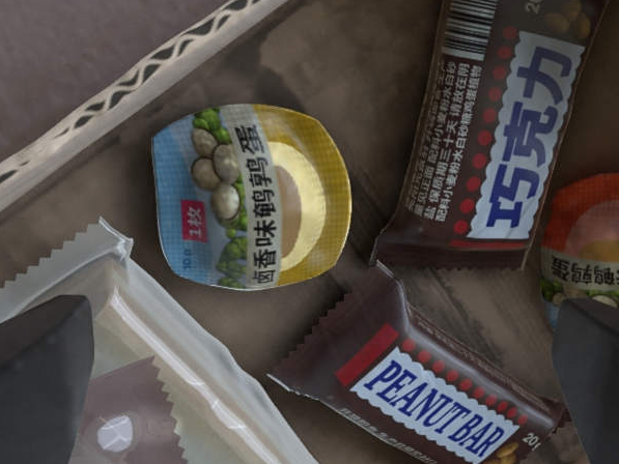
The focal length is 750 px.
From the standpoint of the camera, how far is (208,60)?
0.165 meters

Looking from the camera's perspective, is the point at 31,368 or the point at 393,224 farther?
the point at 393,224

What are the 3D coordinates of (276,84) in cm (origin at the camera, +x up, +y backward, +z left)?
(3.3, -16.9, 0.7)

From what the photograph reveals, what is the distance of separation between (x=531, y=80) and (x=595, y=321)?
0.080 metres

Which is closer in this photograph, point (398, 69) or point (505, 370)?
point (398, 69)

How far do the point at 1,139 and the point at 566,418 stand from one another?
165mm

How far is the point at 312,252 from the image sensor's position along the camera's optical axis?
172 mm

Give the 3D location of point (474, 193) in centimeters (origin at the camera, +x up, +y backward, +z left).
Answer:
(0.9, -16.9, -3.7)

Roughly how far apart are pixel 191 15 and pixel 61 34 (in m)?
0.029

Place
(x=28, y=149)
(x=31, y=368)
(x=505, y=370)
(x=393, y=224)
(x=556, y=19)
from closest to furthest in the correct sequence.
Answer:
(x=31, y=368)
(x=28, y=149)
(x=556, y=19)
(x=393, y=224)
(x=505, y=370)

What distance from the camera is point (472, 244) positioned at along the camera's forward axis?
17.6cm

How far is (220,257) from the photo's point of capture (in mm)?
166

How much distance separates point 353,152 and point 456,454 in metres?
0.084

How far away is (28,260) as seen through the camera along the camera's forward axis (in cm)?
17.4

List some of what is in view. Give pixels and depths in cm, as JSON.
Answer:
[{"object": "egg snack pack", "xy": [243, 181], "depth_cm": 15.8}, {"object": "brown chocolate bar", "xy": [505, 119], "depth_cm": 16.5}]

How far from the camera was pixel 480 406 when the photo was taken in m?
0.192

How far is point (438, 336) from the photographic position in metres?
0.186

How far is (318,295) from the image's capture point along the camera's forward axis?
19.2 cm
